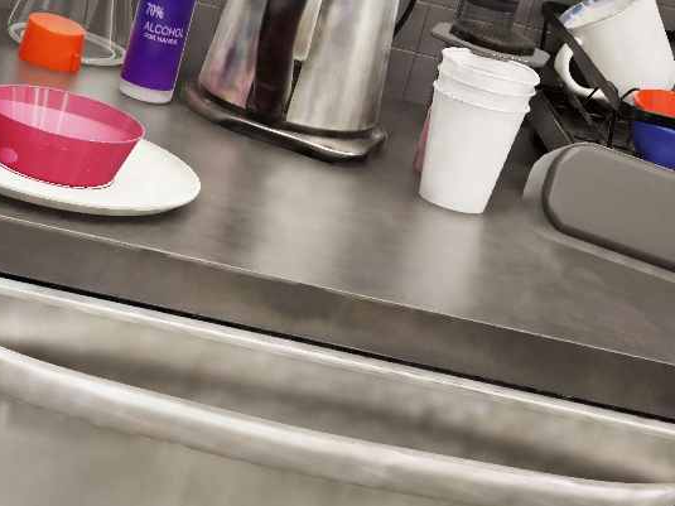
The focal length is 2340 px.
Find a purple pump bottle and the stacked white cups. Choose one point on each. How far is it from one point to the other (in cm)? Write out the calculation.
Purple pump bottle: at (148, 59), depth: about 194.8 cm
Stacked white cups: at (458, 148), depth: about 185.1 cm
Gap in the image plane: about 26.0 cm
Depth gap = 194.8 - 185.1 = 9.7 cm
Straight-line distance = sqrt(gap in the image plane^2 + depth gap^2) = sqrt(26.0^2 + 9.7^2) = 27.8 cm
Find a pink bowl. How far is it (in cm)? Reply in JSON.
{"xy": [32, 123], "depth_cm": 174.2}
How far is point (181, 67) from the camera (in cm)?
210.8
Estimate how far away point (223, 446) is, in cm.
157.2
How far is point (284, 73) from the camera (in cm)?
187.3
